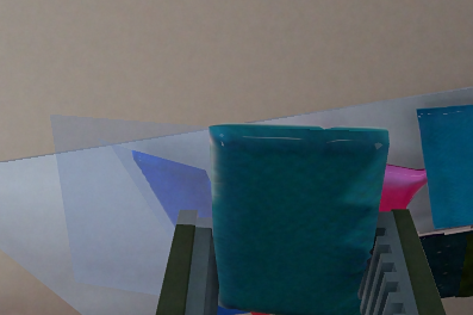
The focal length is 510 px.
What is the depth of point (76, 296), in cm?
26.6
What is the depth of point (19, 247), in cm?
22.6
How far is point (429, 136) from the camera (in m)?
0.16
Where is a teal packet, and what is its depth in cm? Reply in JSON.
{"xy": [291, 183], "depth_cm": 8.1}
